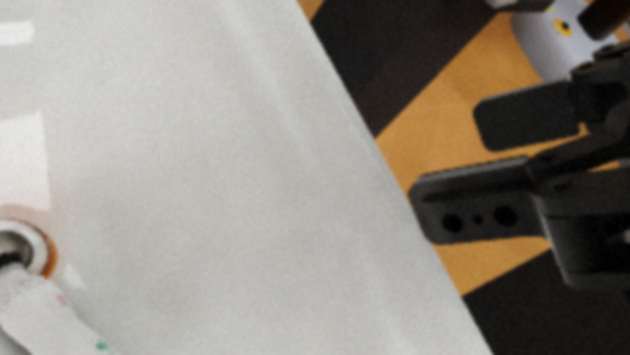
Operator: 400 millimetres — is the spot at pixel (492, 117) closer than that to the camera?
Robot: yes
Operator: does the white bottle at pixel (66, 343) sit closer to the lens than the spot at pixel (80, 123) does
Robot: yes
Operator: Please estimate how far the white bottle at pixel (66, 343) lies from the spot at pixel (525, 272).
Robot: approx. 439 millimetres
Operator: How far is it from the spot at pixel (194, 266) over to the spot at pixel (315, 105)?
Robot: approx. 171 millimetres
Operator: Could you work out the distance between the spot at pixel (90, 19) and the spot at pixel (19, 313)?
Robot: approx. 278 millimetres
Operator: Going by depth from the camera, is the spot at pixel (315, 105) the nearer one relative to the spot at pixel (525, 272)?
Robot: yes
